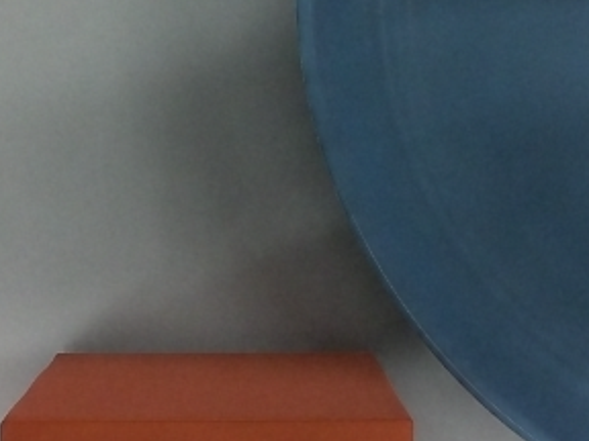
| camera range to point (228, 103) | 26 centimeters |
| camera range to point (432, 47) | 26 centimeters |
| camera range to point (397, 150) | 25 centimeters |
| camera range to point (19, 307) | 26 centimeters |
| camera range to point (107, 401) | 21 centimeters |
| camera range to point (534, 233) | 26 centimeters |
